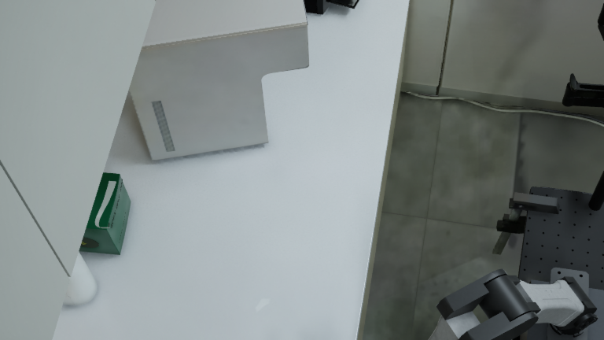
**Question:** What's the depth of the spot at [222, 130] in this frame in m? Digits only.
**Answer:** 1.97

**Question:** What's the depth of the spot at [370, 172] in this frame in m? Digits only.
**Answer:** 2.01

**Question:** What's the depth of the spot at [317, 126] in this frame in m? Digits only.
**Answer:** 2.07

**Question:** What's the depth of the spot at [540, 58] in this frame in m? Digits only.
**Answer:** 2.80

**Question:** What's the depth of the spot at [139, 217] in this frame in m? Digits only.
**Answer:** 1.98

